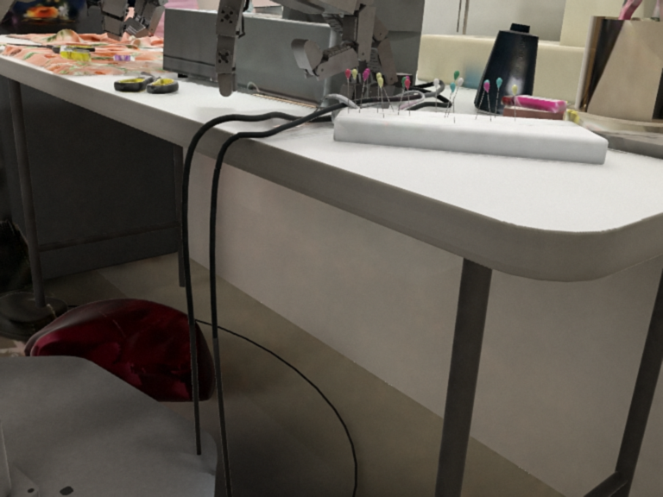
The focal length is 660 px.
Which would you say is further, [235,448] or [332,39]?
[235,448]

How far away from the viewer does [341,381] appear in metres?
1.673

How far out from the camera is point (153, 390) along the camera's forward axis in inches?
60.27

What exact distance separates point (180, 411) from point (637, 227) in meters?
1.294

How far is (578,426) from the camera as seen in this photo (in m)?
1.257

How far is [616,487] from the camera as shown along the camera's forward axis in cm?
101.1

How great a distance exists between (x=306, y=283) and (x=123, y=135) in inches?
32.36

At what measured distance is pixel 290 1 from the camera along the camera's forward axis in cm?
63.0

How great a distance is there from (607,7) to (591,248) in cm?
63.6

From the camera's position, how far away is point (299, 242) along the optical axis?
186.3 cm

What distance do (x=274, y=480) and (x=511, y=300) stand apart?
596 millimetres

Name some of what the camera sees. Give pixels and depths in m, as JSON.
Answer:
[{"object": "black power cords", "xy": [185, 250], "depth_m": 0.644}, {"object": "white block pincushion", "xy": [417, 131], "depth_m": 0.585}]

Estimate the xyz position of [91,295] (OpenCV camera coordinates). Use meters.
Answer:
(-0.756, 0.149, 2.083)

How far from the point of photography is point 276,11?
1.364 meters

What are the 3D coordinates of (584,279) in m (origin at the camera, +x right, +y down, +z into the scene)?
(0.153, 0.019, 0.398)

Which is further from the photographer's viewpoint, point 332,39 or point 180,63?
point 180,63

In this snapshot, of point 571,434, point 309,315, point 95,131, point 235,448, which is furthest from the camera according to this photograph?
point 95,131

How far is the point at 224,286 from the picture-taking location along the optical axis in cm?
219.8
